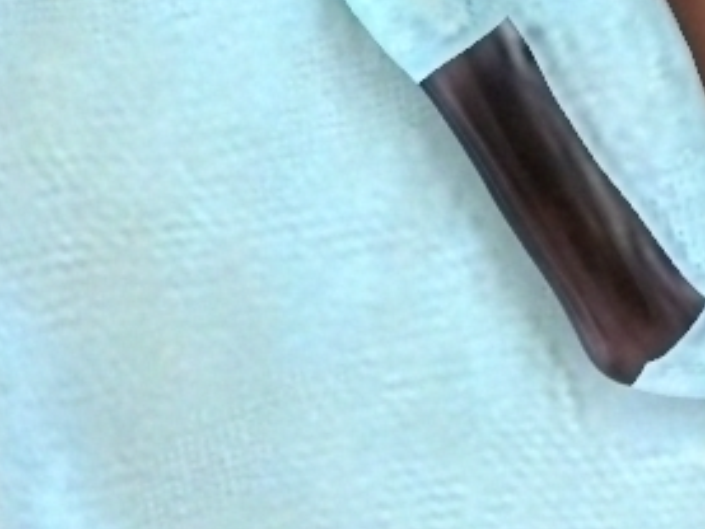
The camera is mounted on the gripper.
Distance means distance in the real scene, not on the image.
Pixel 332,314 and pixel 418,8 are 4.8 centimetres apart.
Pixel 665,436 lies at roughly 24.5 centimetres from the camera.
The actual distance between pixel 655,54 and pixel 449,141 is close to 2.9 centimetres.
